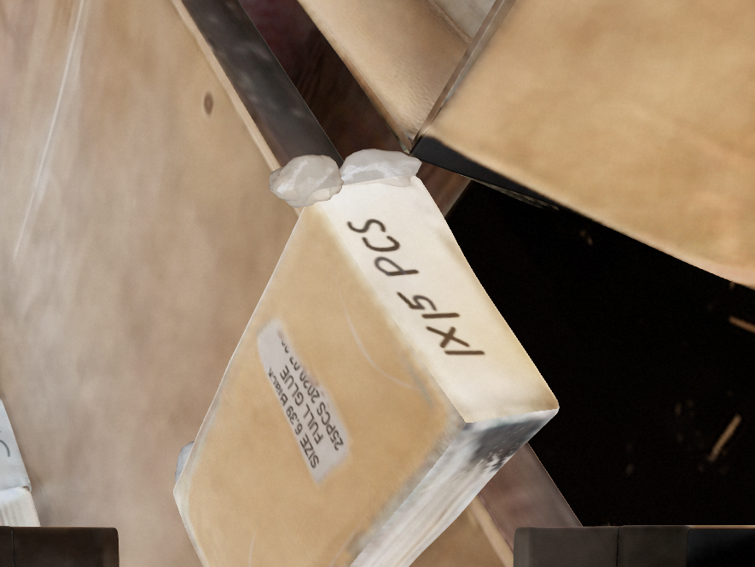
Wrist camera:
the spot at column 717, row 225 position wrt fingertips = 0.156 m right, 0.068 m up, 0.161 m forward
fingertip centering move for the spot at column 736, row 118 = 0.150 m right, 0.106 m up
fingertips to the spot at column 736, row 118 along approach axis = 0.138 m
